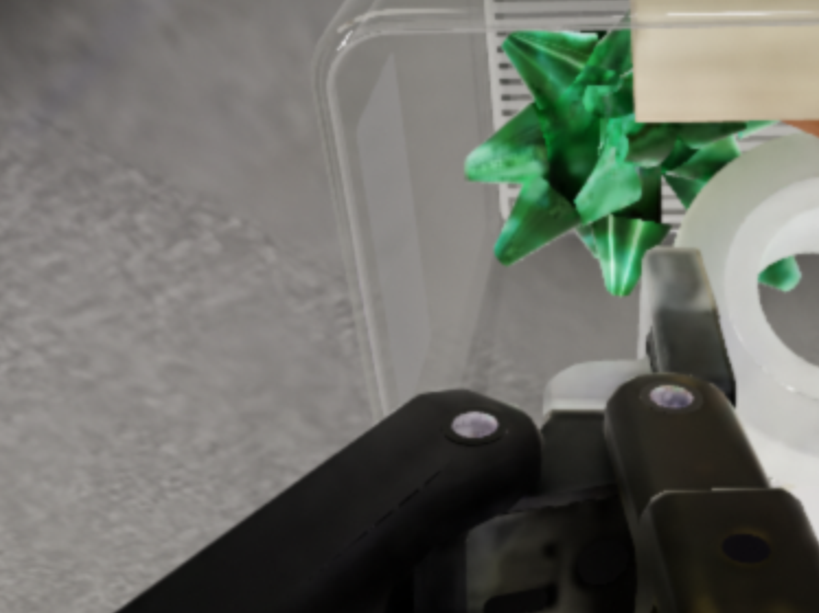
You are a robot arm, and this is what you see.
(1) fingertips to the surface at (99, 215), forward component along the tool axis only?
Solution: 8.3 cm
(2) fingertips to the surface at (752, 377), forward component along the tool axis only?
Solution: 1.9 cm
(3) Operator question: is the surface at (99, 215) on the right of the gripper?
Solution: no
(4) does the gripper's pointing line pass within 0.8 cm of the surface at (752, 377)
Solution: no
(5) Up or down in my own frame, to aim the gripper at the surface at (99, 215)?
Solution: down
